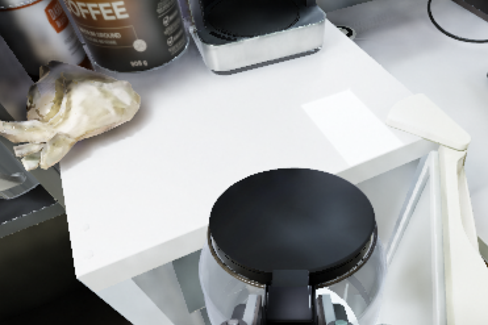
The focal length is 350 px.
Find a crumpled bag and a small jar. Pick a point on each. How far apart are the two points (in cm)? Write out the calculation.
Crumpled bag: pixel (55, 103), depth ≈ 42.1 cm
Small jar: pixel (36, 21), depth ≈ 44.6 cm
Offset in the image plane ≈ 12.0 cm
Depth offset = 44.6 - 42.1 = 2.5 cm
Total distance = √(offset in the image plane² + depth offset²) = √(12.0² + 2.5²) = 12.3 cm
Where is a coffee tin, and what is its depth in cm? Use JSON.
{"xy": [134, 3], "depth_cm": 47.8}
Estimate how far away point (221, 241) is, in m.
0.223
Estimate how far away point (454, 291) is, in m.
0.335
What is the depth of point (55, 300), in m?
1.154
